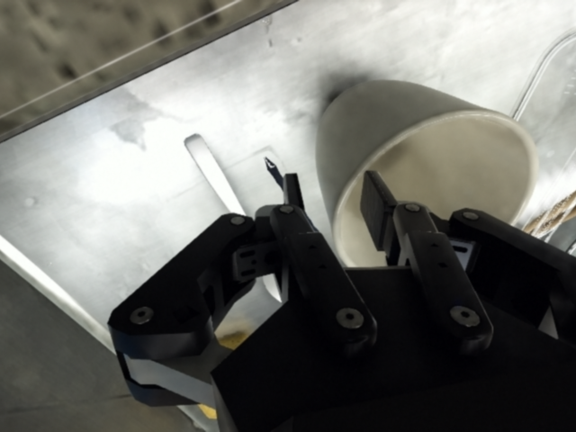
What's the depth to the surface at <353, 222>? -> roughly 20.3 cm
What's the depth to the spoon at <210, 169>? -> roughly 22.2 cm
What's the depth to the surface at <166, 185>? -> roughly 22.8 cm
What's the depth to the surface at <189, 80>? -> roughly 19.3 cm
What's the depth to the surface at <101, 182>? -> roughly 21.8 cm
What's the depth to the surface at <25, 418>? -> roughly 20.2 cm
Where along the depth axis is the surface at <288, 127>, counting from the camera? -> roughly 22.0 cm
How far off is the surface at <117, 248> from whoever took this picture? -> roughly 24.8 cm
